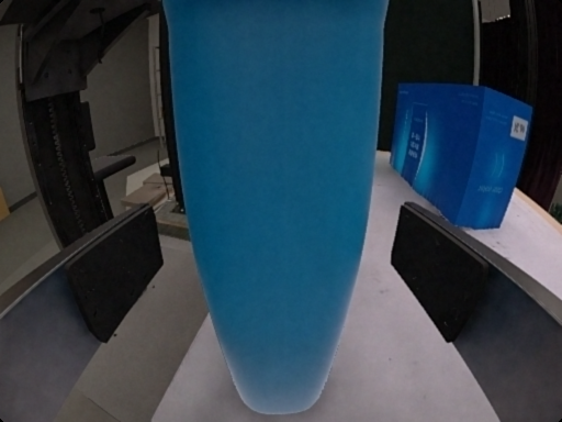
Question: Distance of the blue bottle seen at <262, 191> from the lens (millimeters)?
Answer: 36 millimeters.

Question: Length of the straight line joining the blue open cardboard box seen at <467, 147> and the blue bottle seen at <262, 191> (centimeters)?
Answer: 27.5 centimeters.

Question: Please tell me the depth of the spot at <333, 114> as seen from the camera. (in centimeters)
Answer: 3.2 centimeters.

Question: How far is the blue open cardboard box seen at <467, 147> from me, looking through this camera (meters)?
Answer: 0.203 meters.

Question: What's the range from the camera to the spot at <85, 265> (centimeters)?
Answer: 4.2 centimeters.

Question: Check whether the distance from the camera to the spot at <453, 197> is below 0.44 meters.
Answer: Yes.

